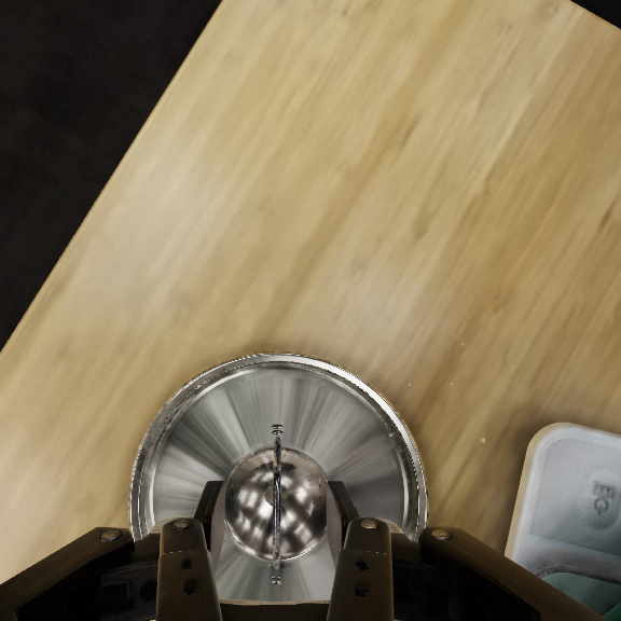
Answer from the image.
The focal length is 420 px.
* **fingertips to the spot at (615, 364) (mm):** 153
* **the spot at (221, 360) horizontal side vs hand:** left
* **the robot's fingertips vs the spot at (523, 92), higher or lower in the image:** lower
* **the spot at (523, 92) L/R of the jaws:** right
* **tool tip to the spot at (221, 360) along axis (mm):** 10
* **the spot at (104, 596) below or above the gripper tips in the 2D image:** below
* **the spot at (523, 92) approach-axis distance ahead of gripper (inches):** 0.4
